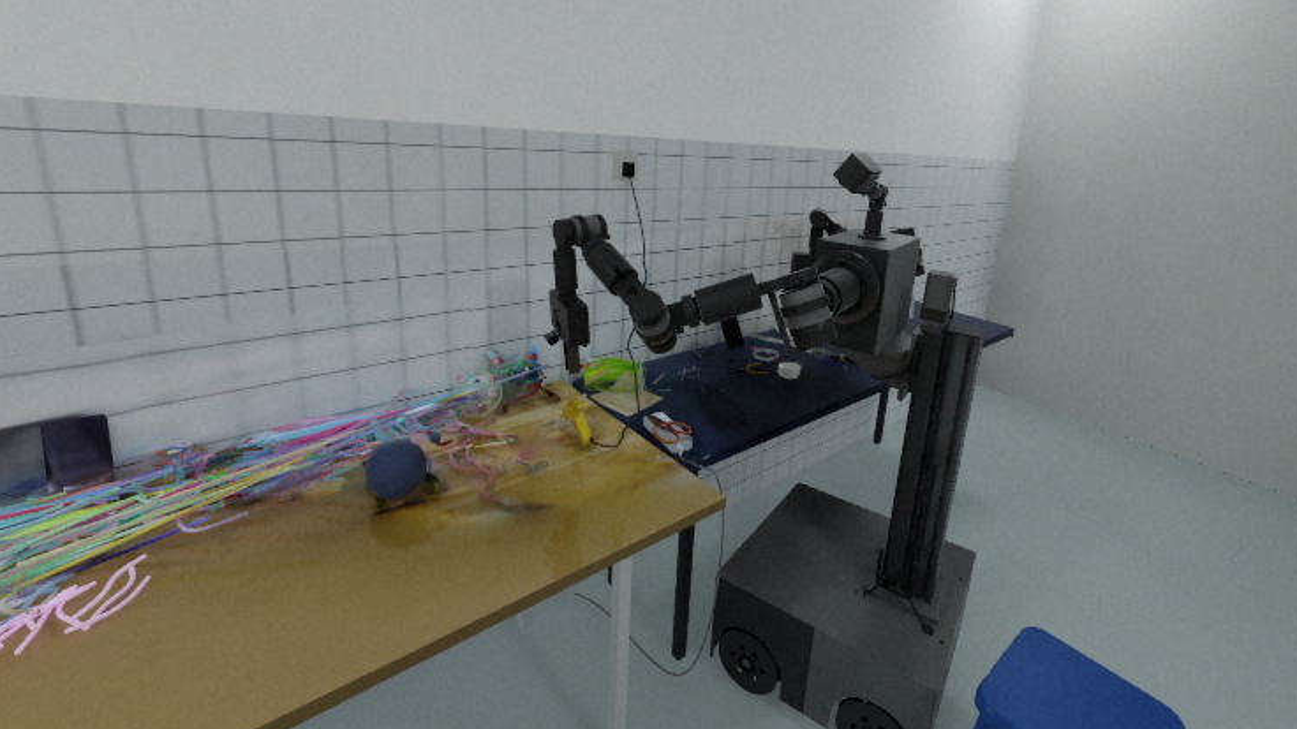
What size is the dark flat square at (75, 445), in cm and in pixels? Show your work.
Actual size: about 12.6 cm
Edges: (72, 419), (82, 490)
Size in the image = sqrt((82 - 72)^2 + (490 - 419)^2) = 72 px
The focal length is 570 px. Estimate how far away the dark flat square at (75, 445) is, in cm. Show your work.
Distance = focal length * actual size / size in the image = 570 * 12.6 / 72 = 99.8 cm
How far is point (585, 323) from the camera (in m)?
1.178
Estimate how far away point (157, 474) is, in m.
1.032
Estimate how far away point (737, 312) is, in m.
1.099
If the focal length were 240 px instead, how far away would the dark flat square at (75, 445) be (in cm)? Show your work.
Distance = focal length * actual size / size in the image = 240 * 12.6 / 72 = 42.0 cm
